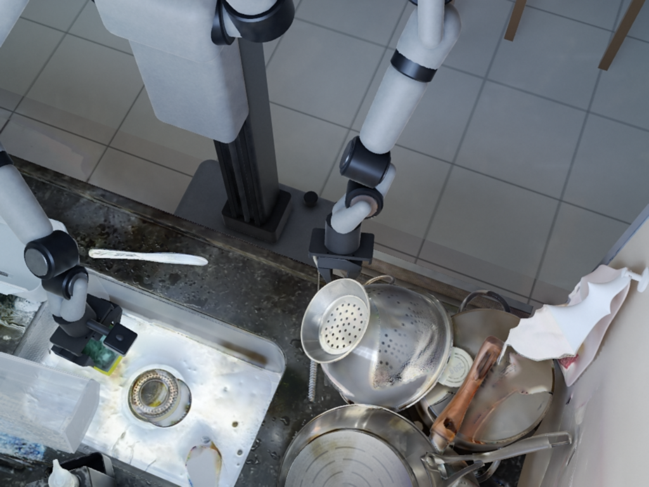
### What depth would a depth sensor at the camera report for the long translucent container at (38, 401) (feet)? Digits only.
4.2

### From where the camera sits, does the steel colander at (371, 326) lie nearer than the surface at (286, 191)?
Yes

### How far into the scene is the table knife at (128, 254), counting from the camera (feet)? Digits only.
4.6

